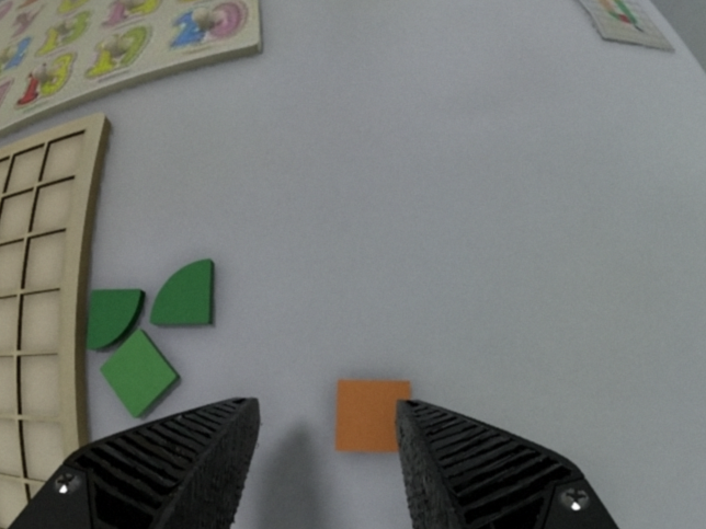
**Question:** What's the camera depth reading for the small picture card seen at (611, 0)? (Unit: centimetres)
**Answer:** 23.1

**Question:** Determine whether the spot at (44, 177) or the spot at (46, 494) is closer to the camera.
**Answer:** spot at (46, 494)

**Question:** Is the spot at (185, 434) nearer to the camera than the spot at (40, 398), or the other way round?
**Answer:** spot at (185, 434)

**Question:** which is deeper the spot at (113, 436) or the spot at (64, 394)
**Answer:** spot at (64, 394)

